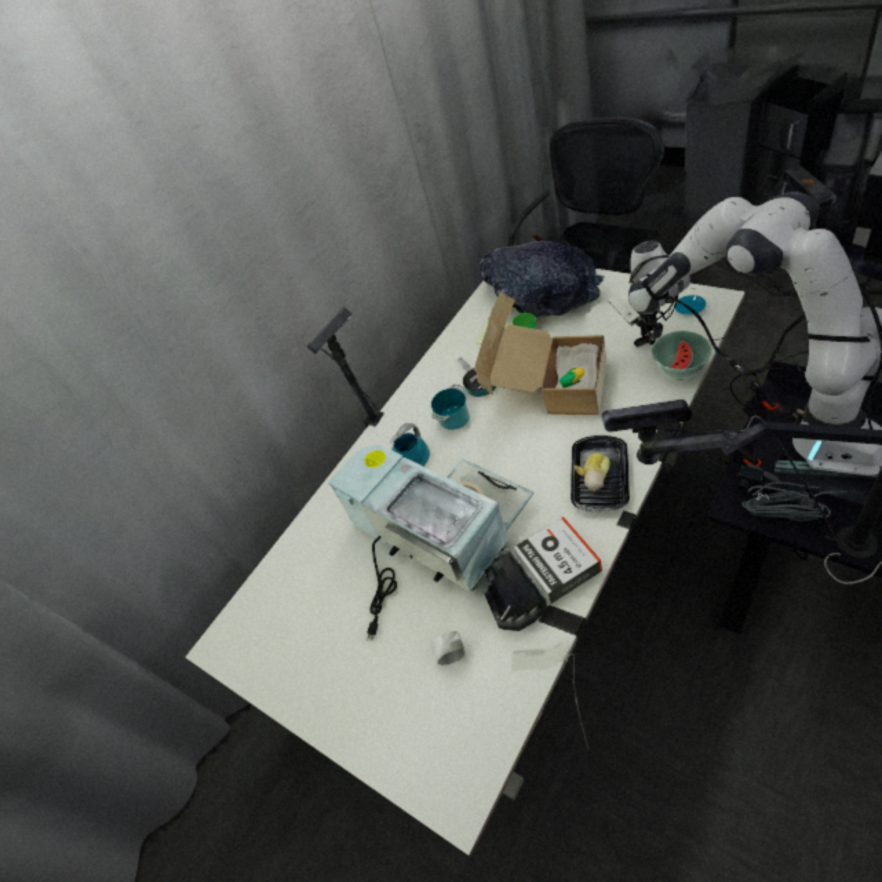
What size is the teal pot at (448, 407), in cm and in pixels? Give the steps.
Physical size ≈ 13.7 cm
Opposite edges: (450, 387), (450, 429)
Size in the image = 429 - 387 = 42 px
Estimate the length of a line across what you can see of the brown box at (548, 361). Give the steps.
Physical size ≈ 38.6 cm
Opposite edges: (483, 339), (603, 380)
Size in the image = √((603 - 483)² + (380 - 339)²) = 127 px
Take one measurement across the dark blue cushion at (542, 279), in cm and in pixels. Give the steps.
Physical size ≈ 42.3 cm
Opposite edges: (482, 279), (603, 279)
Size in the image = 603 - 482 = 121 px
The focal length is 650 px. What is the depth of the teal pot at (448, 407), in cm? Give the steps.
Depth = focal length · physical size / size in the image = 650 · 13.7 / 42 = 212.0 cm
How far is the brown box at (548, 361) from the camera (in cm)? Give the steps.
Depth = focal length · physical size / size in the image = 650 · 38.6 / 127 = 197.6 cm
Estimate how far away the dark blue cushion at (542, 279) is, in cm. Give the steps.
Depth = focal length · physical size / size in the image = 650 · 42.3 / 121 = 227.2 cm
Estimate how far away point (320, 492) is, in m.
2.02
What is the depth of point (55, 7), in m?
1.30
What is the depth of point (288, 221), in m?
1.96
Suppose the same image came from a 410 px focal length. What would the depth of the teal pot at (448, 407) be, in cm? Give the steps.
Depth = focal length · physical size / size in the image = 410 · 13.7 / 42 = 133.7 cm
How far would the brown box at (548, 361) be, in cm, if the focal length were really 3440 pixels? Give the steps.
Depth = focal length · physical size / size in the image = 3440 · 38.6 / 127 = 1045.5 cm
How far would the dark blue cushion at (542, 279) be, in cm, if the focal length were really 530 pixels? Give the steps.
Depth = focal length · physical size / size in the image = 530 · 42.3 / 121 = 185.3 cm
